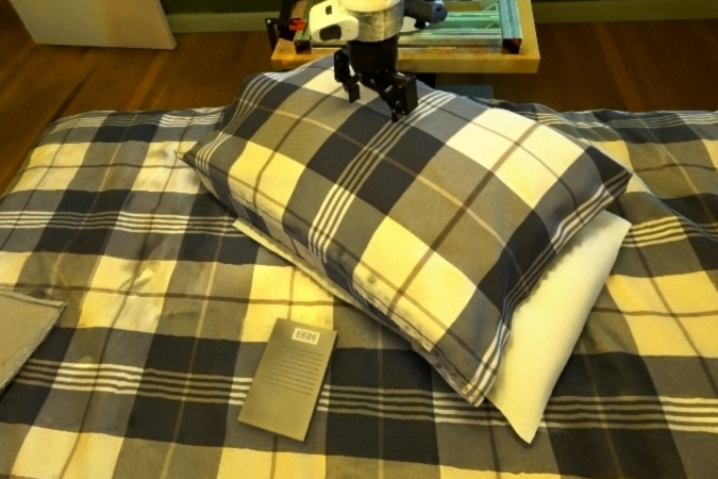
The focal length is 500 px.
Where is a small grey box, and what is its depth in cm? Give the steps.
Location: (285, 402)
Opposite edges: (270, 435), (307, 324)
Span in pixels = √((307 − 270)² + (435 − 324)²) = 117 px
Real span ≈ 17.2 cm
Depth = focal length × real span / span in pixels = 500 × 17.2 / 117 = 73.5 cm
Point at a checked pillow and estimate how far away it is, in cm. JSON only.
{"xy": [343, 182], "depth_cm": 75.8}
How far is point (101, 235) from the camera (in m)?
1.007
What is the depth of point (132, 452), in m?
0.739
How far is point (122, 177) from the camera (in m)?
1.113
